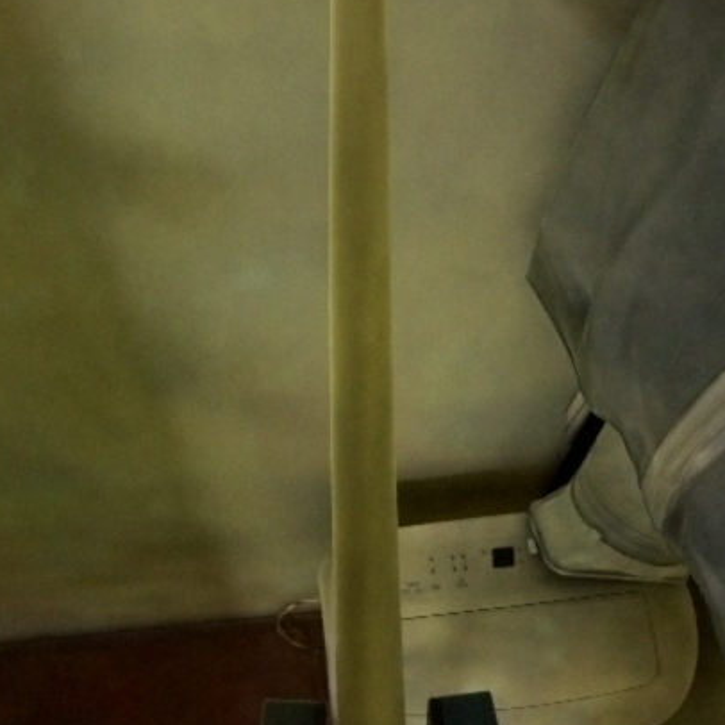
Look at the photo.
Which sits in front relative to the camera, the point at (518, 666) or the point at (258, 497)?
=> the point at (518, 666)
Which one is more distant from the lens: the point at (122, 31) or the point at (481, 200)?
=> the point at (481, 200)
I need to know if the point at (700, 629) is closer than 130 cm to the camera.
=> yes
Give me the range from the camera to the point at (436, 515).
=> approx. 112.9 cm
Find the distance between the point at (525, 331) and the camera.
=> approx. 77.9 cm
